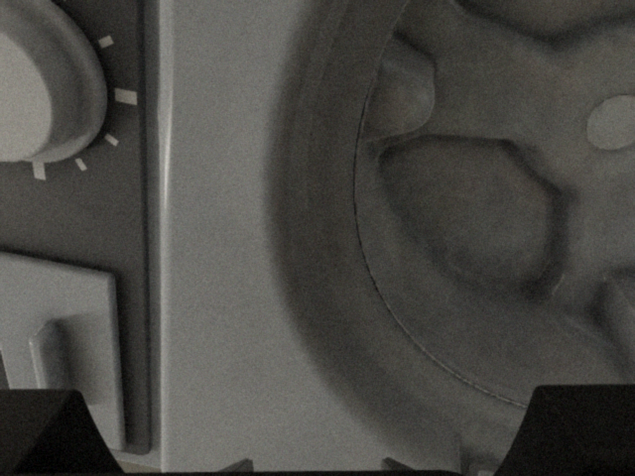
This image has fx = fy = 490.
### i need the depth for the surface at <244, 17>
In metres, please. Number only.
0.114

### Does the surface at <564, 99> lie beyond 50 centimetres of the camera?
No

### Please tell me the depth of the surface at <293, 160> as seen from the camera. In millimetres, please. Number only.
140

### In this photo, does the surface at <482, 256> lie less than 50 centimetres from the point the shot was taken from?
Yes

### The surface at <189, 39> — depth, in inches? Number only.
4.7

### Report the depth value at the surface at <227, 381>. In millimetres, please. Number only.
178

